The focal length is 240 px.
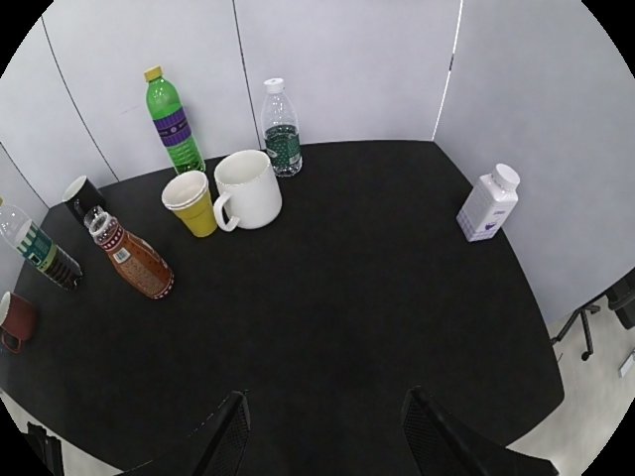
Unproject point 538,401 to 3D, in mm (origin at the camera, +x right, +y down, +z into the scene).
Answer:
(305, 226, 183)

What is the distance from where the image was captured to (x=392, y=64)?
1.206 feet

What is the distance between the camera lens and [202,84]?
1.176 ft

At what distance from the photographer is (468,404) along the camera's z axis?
20.6cm

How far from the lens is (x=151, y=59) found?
0.938 ft

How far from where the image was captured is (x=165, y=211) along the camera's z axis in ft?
1.330

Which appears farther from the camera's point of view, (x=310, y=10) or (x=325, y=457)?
(x=310, y=10)

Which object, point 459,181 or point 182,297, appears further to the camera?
point 459,181

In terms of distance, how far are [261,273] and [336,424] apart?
0.708 ft

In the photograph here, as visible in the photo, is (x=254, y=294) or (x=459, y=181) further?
(x=459, y=181)

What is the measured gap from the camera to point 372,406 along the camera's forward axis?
221 mm

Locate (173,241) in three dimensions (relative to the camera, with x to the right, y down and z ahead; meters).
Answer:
(-0.243, 0.006, 0.363)

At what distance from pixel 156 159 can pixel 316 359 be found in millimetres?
538

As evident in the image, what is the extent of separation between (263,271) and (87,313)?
34.3 centimetres

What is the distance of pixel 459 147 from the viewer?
427 millimetres

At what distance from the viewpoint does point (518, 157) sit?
0.284 m

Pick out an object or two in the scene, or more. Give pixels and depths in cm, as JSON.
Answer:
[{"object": "yellow cup", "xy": [195, 186], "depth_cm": 34.8}, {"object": "clear water bottle", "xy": [274, 119], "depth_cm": 34.0}, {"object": "cola bottle", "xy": [50, 266], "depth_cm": 24.0}, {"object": "green soda bottle", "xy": [177, 130], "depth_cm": 35.2}, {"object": "brown coffee bottle", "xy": [125, 257], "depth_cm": 22.4}, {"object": "white container", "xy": [487, 202], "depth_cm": 28.4}]

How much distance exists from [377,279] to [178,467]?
301 millimetres
